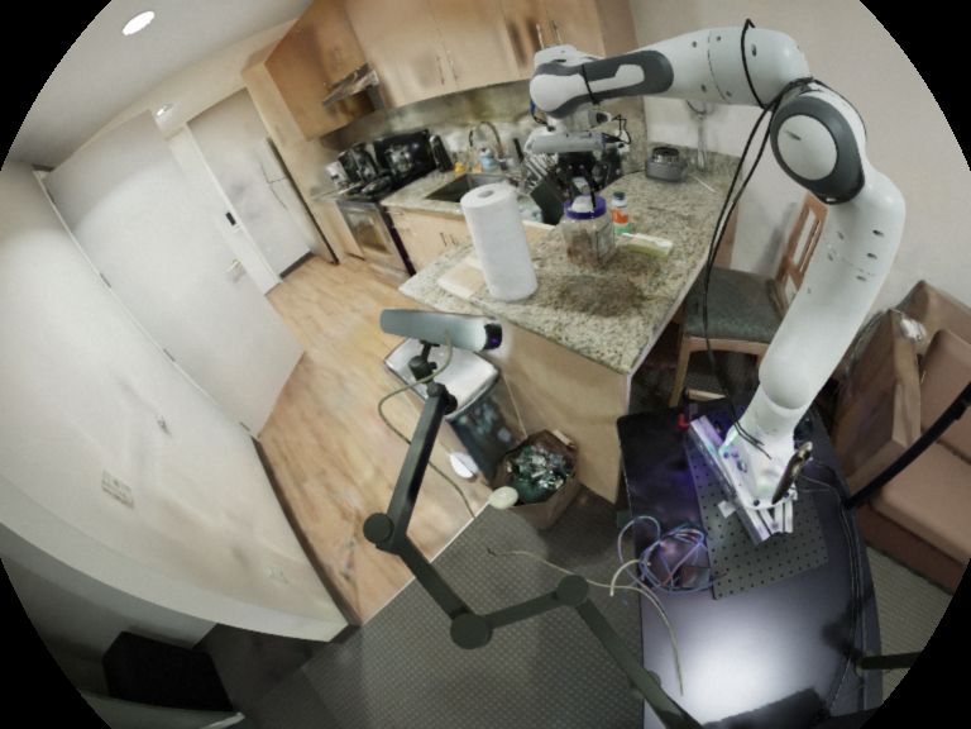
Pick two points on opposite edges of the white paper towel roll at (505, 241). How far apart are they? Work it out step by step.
Real size ≈ 12.5 cm
Edge pixels: (476, 250), (525, 235)
Size in pixels = √((525 - 476)² + (250 - 235)²) = 51 px
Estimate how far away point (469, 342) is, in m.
0.368
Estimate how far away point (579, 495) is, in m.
1.488
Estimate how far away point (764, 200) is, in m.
1.099
